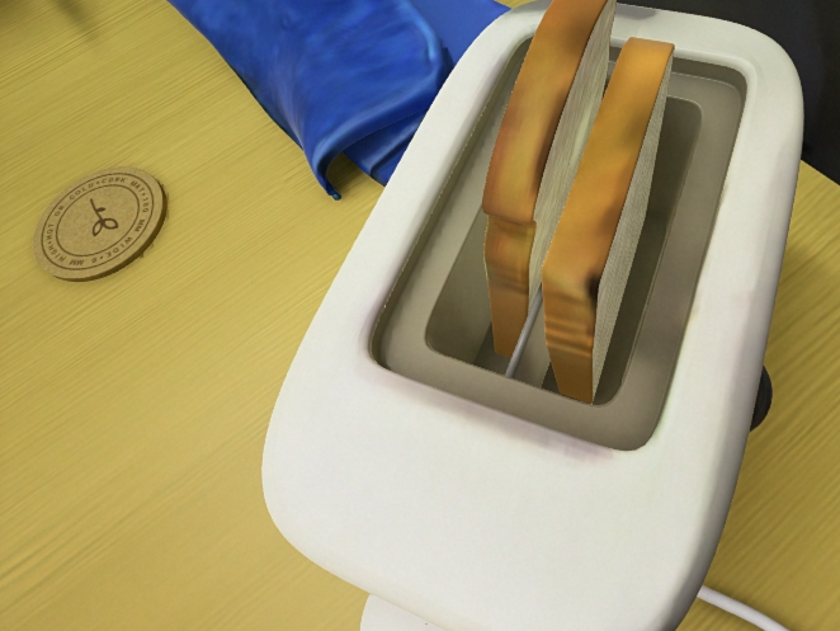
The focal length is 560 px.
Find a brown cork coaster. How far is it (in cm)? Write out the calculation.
Location: (102, 245)
Endpoints: (50, 274), (150, 174)
Size in the image = sqrt((150 - 50)^2 + (274 - 174)^2) = 141 px
Actual size: about 9.8 cm
Depth = focal length * actual size / size in the image = 560 * 9.8 / 141 = 38.9 cm
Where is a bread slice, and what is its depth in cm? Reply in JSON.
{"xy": [603, 219], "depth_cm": 14.3}
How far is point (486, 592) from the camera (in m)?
0.14
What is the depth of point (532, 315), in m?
0.18
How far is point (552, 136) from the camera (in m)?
0.14
